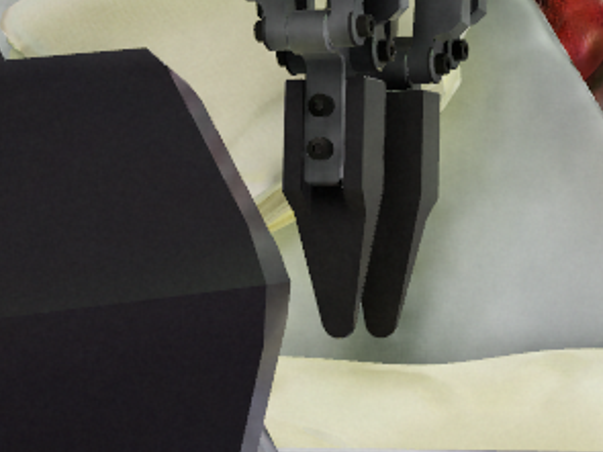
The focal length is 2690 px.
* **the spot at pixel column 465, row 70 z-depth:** 71.0 cm.
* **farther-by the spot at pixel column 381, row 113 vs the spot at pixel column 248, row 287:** 31.6 cm.
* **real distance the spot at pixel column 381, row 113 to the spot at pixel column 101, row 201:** 31.6 cm.
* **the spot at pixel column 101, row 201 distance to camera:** 31.1 cm.
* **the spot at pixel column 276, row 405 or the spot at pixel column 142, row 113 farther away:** The spot at pixel column 276, row 405.
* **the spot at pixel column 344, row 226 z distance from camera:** 62.2 cm.
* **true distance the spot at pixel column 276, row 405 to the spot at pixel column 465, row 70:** 11.8 cm.
